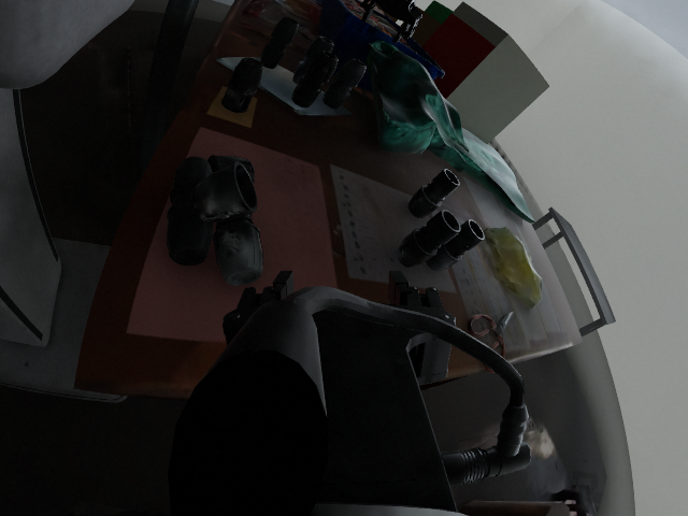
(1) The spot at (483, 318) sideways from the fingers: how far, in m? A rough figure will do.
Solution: Right: 0.24 metres
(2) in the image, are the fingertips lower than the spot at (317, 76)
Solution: Yes
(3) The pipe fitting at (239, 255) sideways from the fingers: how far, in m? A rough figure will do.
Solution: Left: 0.09 metres
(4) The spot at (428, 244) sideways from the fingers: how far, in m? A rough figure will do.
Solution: Right: 0.11 metres
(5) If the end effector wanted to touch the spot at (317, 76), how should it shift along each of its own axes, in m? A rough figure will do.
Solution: Left: 0.04 metres / up: 0.24 metres / forward: 0.36 metres
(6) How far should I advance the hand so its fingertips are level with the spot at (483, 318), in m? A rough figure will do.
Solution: 0.27 metres
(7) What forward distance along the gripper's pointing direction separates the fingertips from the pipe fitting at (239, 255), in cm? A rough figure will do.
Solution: 8 centimetres
